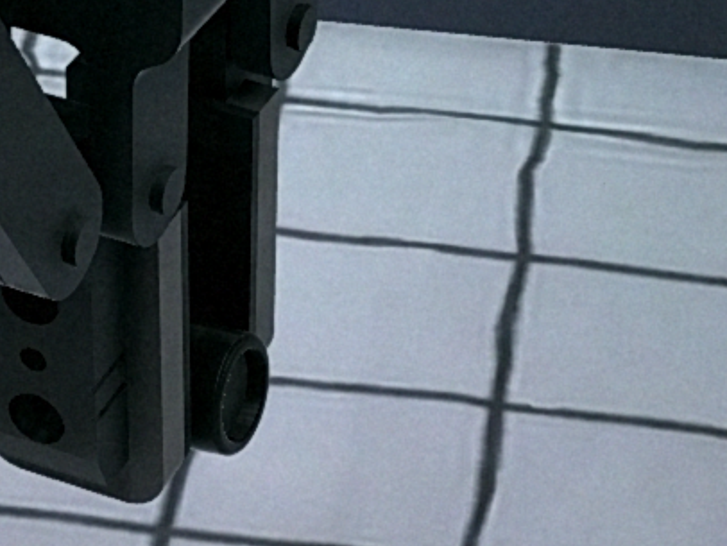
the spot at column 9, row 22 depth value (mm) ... 314
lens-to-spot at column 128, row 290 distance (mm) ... 337
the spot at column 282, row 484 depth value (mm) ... 524
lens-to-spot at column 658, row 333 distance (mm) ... 557
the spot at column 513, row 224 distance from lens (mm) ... 578
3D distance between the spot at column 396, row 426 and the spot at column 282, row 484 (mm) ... 23
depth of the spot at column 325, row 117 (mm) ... 600
